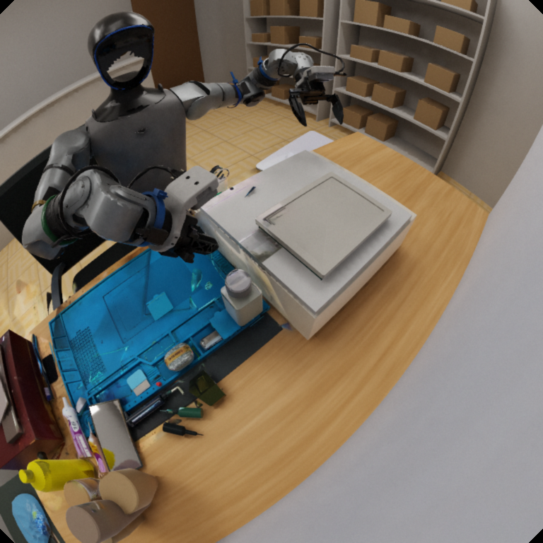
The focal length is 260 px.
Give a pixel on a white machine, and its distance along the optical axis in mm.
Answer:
(305, 254), 374 mm

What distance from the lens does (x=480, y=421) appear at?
11.2 centimetres

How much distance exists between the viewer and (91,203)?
216mm

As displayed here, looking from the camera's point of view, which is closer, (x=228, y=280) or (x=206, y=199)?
(x=206, y=199)

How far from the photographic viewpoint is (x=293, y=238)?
1.294 feet

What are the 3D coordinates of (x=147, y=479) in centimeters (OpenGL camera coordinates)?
(-18.4, -30.8, -26.4)

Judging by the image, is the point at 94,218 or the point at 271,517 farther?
the point at 271,517

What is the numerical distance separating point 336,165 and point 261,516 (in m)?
0.709

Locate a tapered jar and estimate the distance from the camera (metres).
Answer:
[119,513], 0.185 metres

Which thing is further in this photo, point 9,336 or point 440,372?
point 9,336

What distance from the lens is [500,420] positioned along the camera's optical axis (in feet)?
0.305

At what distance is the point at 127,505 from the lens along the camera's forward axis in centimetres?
20.3

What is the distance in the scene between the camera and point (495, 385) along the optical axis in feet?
0.413

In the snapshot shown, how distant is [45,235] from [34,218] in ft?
0.146

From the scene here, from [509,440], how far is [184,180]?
0.384 m

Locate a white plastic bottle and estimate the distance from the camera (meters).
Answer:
(240,307), 0.392 meters

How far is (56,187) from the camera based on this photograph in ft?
0.956

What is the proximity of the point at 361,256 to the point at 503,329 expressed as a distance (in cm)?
25.3

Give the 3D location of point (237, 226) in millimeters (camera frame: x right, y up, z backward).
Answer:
(-59, 77, -437)

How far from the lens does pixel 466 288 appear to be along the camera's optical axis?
1.338 ft
